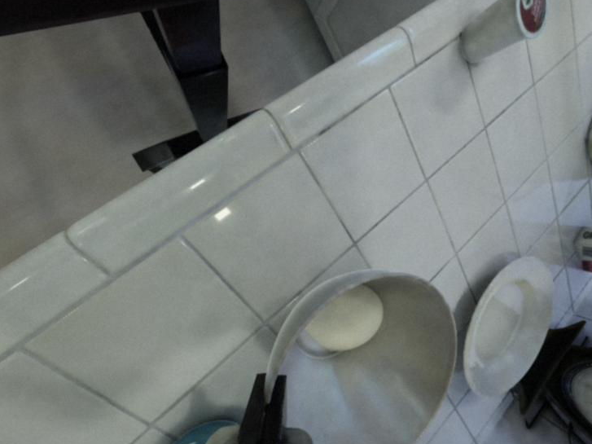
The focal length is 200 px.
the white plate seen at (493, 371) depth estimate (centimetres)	28.5
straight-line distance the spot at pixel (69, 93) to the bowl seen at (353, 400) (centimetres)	129.4
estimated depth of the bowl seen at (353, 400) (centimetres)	14.3
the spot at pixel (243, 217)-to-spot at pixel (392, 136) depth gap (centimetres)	3.8
